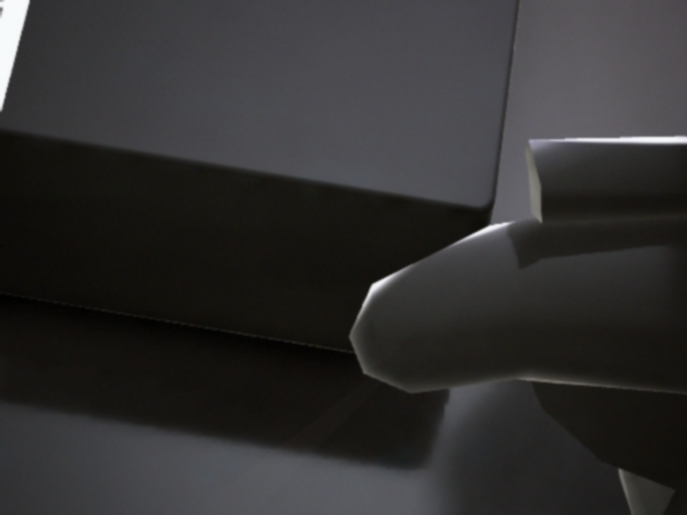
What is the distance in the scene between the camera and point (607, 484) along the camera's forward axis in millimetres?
517

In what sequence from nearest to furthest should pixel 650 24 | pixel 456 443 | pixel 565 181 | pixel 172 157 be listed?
pixel 565 181, pixel 172 157, pixel 456 443, pixel 650 24

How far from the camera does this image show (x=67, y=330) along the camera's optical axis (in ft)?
1.745

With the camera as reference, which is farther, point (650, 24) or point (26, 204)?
point (650, 24)

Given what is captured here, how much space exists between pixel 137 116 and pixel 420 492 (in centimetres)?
11.3

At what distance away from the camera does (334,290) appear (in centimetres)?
51.3

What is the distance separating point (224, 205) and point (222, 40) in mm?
44

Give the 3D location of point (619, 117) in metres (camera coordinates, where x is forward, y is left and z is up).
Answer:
(0.599, -0.078, 0.040)

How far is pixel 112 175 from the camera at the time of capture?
49.3 centimetres

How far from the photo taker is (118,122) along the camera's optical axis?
0.492 meters

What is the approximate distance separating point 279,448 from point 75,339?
0.060m

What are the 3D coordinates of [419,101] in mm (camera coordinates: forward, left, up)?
(506, -18, 37)

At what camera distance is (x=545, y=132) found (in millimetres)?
593

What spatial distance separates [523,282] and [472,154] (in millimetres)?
101

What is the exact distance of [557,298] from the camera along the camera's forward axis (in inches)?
15.69

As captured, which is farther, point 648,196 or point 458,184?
point 458,184

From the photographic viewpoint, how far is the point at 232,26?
1.695 feet

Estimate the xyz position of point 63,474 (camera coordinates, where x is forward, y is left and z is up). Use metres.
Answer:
(0.504, 0.067, -0.052)

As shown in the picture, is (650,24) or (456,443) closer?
(456,443)

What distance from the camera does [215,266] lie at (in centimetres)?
51.3

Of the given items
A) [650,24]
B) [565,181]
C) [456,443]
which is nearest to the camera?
[565,181]

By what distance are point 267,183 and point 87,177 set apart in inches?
1.70
